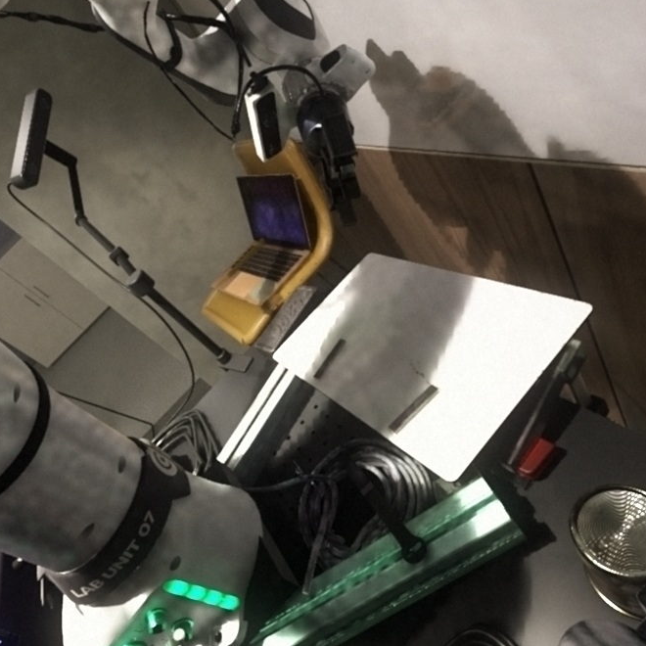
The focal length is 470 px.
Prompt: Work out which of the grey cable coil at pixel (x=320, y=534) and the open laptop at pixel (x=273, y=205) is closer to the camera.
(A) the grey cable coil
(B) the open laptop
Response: A

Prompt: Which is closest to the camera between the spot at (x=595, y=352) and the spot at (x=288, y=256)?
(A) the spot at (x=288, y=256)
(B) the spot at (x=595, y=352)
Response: B

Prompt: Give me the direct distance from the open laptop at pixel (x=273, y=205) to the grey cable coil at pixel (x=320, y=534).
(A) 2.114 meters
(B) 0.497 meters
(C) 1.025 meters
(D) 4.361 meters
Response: C

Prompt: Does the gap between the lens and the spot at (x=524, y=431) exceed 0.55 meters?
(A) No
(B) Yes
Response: A

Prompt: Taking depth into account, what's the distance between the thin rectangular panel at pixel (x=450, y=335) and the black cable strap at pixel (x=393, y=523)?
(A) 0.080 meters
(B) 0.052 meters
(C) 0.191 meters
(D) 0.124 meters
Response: C

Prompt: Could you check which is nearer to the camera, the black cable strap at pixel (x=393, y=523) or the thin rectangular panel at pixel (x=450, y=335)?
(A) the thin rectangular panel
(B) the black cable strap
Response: B

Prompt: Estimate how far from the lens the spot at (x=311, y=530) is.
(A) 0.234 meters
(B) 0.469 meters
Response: B

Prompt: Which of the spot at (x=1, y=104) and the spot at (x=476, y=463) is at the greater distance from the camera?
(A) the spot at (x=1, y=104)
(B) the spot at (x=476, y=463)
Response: A

